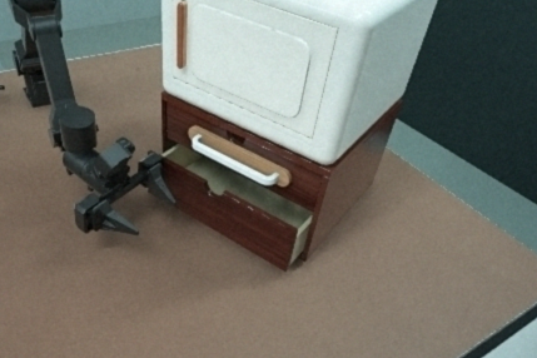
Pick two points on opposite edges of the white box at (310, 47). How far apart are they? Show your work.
True span: about 42.5 cm
Edge pixels: (161, 11), (411, 72)
Span in pixels = sqrt((411 - 161)^2 + (72 - 11)^2) = 257 px
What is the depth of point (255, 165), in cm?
79.0
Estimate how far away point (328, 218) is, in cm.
84.2
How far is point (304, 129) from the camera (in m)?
0.69
